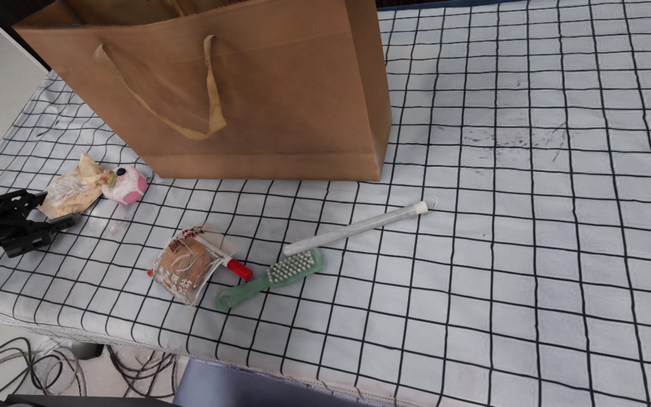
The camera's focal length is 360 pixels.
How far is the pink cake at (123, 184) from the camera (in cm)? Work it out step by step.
True span ≈ 6.7 cm
Endpoints: (107, 198), (138, 171)
Span in the image = √((138 − 107)² + (198 − 171)²) = 41 px
Distance = focal length × true span / span in the image = 360 × 6.7 / 41 = 58.8 cm
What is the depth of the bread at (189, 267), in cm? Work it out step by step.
True span ≈ 10.9 cm
Endpoints: (168, 292), (219, 232)
Span in the image = √((219 − 168)² + (292 − 232)²) = 79 px
Distance = focal length × true span / span in the image = 360 × 10.9 / 79 = 49.7 cm
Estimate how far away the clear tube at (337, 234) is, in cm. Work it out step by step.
True span ≈ 19.2 cm
Endpoints: (283, 252), (415, 209)
Span in the image = √((415 − 283)² + (252 − 209)²) = 139 px
Distance = focal length × true span / span in the image = 360 × 19.2 / 139 = 49.7 cm
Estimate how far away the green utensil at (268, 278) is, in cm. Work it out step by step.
True span ≈ 16.6 cm
Endpoints: (214, 302), (323, 255)
Span in the image = √((323 − 214)² + (302 − 255)²) = 119 px
Distance = focal length × true span / span in the image = 360 × 16.6 / 119 = 50.2 cm
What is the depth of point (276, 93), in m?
0.42
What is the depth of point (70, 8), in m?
0.47
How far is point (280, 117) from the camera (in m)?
0.45
